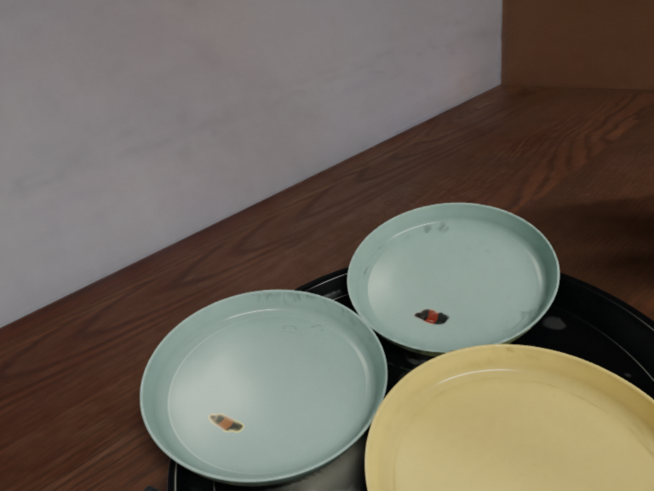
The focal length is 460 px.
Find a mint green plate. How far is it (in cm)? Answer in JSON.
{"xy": [477, 296], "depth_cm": 40.5}
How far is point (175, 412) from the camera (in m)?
0.337
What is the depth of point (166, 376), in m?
0.363
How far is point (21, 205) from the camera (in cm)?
51.9
